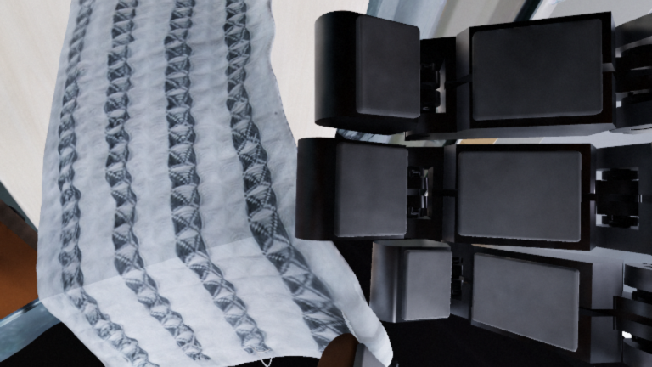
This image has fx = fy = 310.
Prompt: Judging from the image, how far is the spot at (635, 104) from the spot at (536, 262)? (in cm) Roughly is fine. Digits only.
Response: 6

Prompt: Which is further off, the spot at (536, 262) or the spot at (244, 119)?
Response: spot at (244, 119)

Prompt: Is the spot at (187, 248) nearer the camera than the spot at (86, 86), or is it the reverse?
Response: spot at (187, 248)

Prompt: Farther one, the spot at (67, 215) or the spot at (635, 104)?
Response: spot at (67, 215)

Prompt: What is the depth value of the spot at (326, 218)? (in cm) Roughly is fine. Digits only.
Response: 9

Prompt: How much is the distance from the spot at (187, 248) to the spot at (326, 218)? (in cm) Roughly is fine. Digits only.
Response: 8

